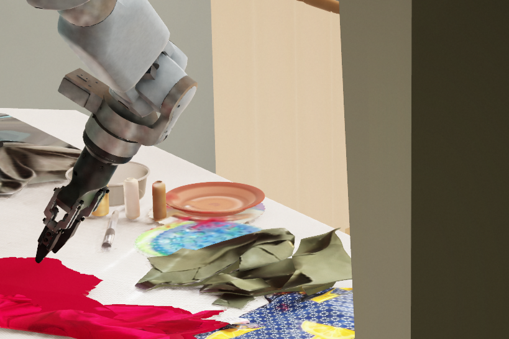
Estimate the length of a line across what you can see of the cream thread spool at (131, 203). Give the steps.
Actual size ≈ 5.8 cm
Edges: (130, 177), (133, 219)
Apparent size = √((133 - 130)² + (219 - 177)²) = 42 px
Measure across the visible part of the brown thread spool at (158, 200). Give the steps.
Actual size ≈ 5.4 cm
Edges: (158, 180), (159, 219)
Apparent size = √((159 - 158)² + (219 - 180)²) = 39 px
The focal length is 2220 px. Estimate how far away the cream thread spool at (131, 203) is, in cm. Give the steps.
Distance = focal length · actual size / apparent size = 2220 · 5.8 / 42 = 306.6 cm
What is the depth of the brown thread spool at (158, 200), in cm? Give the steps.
Distance = focal length · actual size / apparent size = 2220 · 5.4 / 39 = 307.4 cm
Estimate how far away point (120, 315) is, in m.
2.746
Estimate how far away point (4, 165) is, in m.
3.286
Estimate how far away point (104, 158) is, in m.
2.791
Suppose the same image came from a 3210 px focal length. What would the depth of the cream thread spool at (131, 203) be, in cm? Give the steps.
Distance = focal length · actual size / apparent size = 3210 · 5.8 / 42 = 443.3 cm
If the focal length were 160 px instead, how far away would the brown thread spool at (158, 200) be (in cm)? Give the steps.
Distance = focal length · actual size / apparent size = 160 · 5.4 / 39 = 22.2 cm
